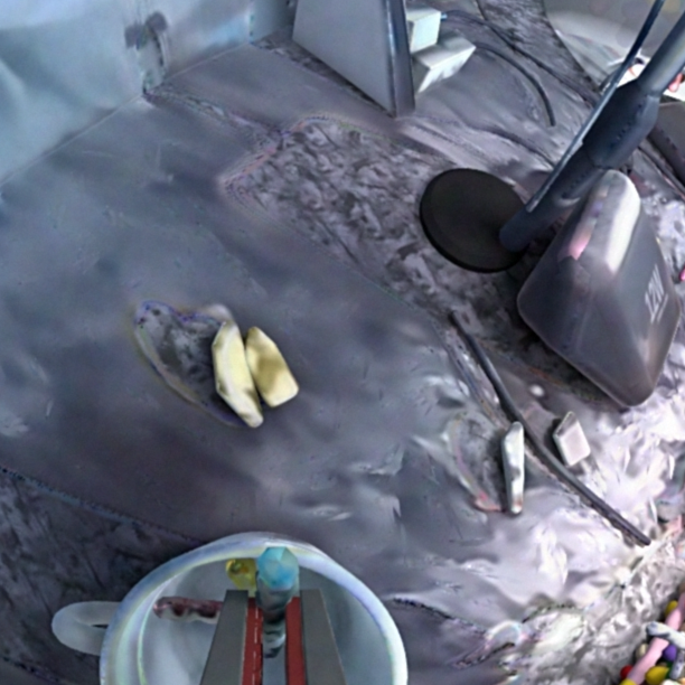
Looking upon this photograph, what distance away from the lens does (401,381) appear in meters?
0.226

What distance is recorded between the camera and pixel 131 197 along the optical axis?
0.242 metres

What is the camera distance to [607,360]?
20.4 centimetres

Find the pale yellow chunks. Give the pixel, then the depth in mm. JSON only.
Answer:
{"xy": [231, 369], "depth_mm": 202}

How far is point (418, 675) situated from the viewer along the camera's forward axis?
183 mm

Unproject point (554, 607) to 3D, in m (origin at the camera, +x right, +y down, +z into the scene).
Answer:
(0.100, 0.123, 0.198)

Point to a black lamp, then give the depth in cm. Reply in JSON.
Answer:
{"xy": [504, 227], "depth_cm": 24.0}

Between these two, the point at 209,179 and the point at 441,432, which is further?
the point at 209,179

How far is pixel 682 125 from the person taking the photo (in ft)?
0.981

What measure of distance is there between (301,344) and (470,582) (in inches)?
5.18

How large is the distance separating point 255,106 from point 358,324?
0.149 meters

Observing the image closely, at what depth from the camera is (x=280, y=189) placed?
25.4 cm

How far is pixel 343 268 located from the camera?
0.795ft

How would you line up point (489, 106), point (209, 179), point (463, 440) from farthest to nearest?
point (489, 106), point (209, 179), point (463, 440)

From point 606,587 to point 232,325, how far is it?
0.216 meters

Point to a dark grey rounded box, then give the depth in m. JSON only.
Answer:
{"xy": [609, 234], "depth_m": 0.183}

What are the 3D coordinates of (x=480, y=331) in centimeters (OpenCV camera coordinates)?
(6.7, -0.4, 24.0)

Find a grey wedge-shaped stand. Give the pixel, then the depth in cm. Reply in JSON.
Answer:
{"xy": [395, 45], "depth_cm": 24.0}

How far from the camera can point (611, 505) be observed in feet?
0.713

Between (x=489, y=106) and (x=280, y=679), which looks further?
(x=489, y=106)

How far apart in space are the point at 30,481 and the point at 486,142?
0.308 metres
